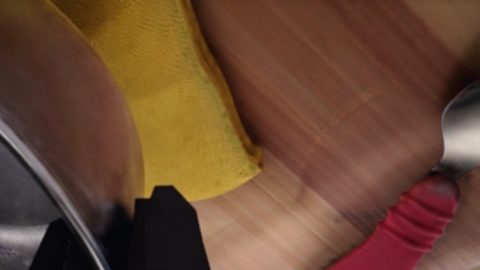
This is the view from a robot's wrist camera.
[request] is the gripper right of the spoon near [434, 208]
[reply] no
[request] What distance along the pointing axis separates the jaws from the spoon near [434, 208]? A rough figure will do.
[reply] Estimated 0.04 m.
